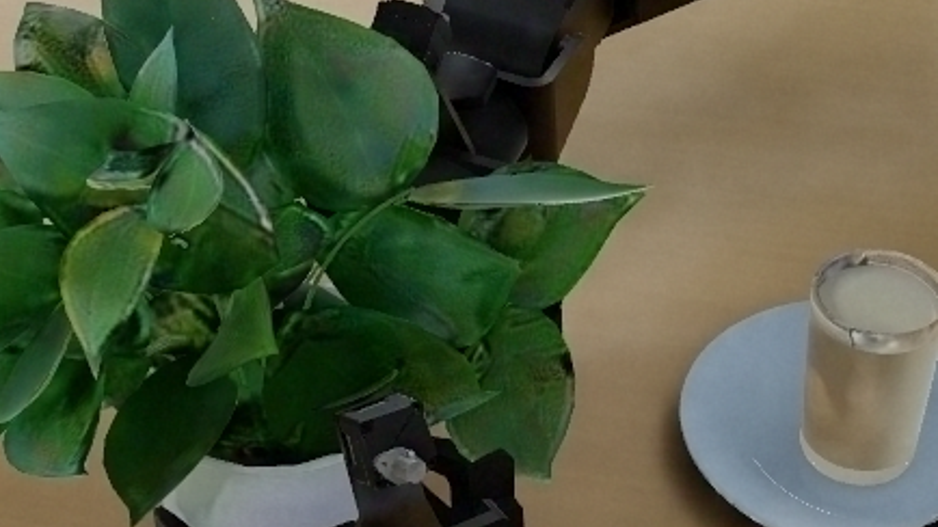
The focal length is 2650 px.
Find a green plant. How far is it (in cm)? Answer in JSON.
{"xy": [236, 119], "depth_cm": 93.6}
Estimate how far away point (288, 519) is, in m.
0.987
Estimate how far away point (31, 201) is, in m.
0.865
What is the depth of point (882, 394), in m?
1.061
